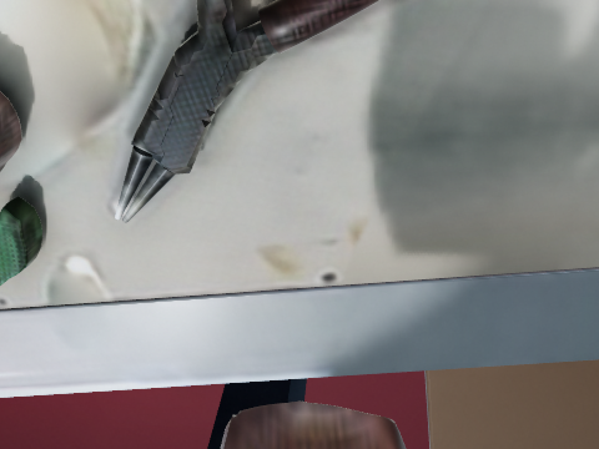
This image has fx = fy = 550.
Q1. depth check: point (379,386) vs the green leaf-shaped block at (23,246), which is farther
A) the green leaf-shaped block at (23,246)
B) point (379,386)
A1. B)

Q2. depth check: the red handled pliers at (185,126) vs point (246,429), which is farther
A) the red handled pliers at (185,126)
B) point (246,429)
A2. A)

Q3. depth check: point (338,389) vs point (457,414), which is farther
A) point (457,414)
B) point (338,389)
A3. B)

